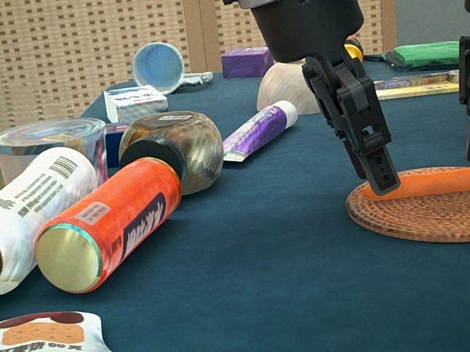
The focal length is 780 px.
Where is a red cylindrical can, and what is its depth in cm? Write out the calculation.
Location: (142, 188)
Opposite edges: (83, 198), (134, 248)
Span in pixels = sqrt((134 - 83)^2 + (248 - 198)^2) = 71 px
Real span: about 5.2 cm
Distance = focal length * real span / span in pixels = 780 * 5.2 / 71 = 57.1 cm
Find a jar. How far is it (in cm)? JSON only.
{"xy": [200, 175], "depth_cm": 69.5}
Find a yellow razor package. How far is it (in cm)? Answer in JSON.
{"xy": [451, 78], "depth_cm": 103.4}
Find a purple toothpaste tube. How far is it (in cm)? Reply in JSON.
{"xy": [257, 132], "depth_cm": 82.4}
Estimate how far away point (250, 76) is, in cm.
126.3
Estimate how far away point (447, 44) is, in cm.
125.1
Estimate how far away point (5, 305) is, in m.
0.524
